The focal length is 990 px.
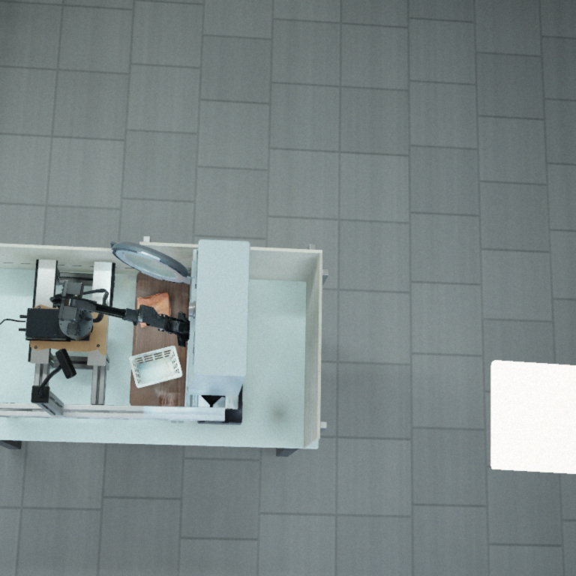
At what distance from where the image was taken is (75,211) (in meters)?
4.11

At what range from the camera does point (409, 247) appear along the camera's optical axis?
13.807 ft

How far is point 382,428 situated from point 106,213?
1.44m

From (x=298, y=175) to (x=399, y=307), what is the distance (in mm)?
708

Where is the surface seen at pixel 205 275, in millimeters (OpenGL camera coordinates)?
(-226, 34, -2714)

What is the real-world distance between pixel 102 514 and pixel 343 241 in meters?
1.48

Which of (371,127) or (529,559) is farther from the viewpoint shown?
(371,127)

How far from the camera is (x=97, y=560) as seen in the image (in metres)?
3.80

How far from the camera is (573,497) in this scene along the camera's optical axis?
13.206ft

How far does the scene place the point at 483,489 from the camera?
4.00m

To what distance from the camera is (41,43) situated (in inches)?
168.08

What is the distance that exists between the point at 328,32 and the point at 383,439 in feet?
5.90

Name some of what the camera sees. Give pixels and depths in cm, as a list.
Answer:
- washing machine door (143,261): 296.3 cm
- white basket (158,368): 312.1 cm

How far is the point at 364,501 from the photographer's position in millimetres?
3944

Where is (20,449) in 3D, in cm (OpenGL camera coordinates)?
(-104.1, -62.9, -386.9)

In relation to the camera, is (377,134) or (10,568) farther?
(377,134)

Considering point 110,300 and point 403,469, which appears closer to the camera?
point 110,300

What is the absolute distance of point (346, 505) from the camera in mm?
3935
